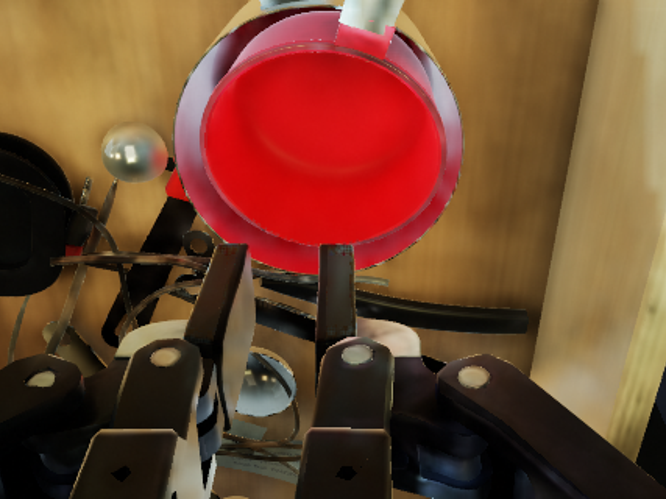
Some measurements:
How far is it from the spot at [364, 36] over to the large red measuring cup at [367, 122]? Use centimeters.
about 5.6 centimeters
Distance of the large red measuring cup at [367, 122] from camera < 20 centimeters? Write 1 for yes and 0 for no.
0
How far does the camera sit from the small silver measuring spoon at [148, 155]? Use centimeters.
about 26.8 centimeters
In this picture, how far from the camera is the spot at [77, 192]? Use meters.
about 0.288 meters
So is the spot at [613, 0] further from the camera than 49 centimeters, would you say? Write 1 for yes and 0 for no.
0
